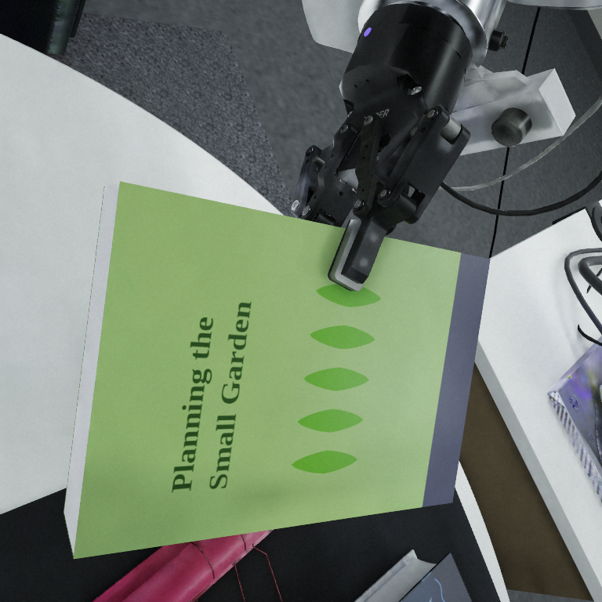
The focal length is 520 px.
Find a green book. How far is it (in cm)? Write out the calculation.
Pixel: (269, 367)
Edge pixels: (258, 531), (297, 218)
Size in pixels = √((297 − 258)² + (531 − 218)²) = 315 px
Real size ≈ 17.6 cm
Depth = focal length × real size / size in pixels = 520 × 17.6 / 315 = 29.1 cm
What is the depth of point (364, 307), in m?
0.312
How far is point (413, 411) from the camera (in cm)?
34.2
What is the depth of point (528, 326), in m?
0.663
